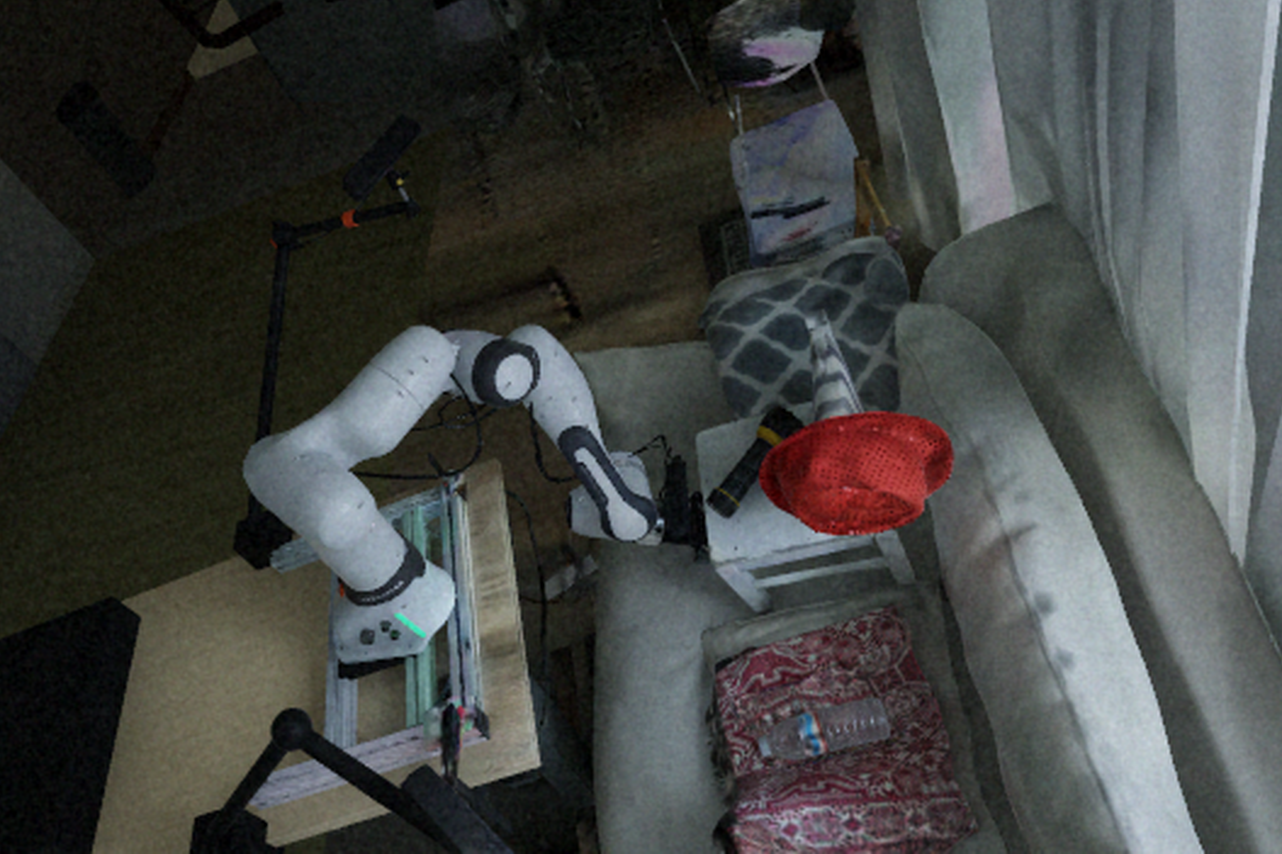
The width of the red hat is 17 centimetres.
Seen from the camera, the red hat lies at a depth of 126 centimetres.
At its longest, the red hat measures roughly 26 centimetres.
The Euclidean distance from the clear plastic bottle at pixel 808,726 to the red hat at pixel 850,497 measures 40 centimetres.
